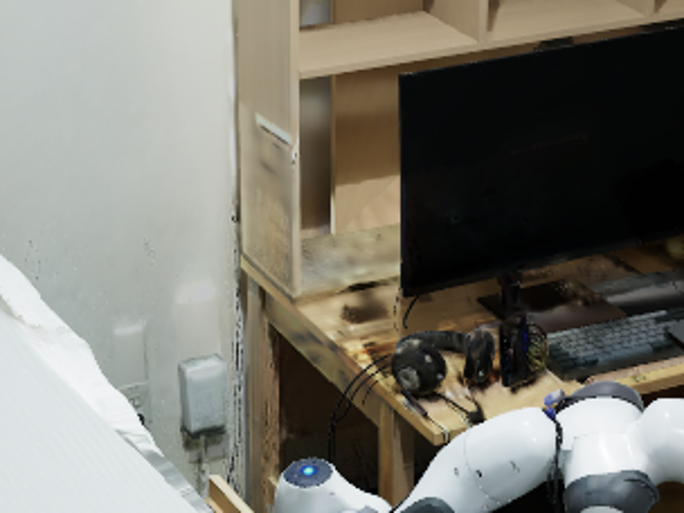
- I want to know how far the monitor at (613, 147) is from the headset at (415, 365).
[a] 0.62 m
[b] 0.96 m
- a
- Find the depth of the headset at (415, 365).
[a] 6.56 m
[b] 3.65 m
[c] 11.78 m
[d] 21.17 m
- b
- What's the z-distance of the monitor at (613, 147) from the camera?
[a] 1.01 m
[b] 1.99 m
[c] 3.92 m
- c
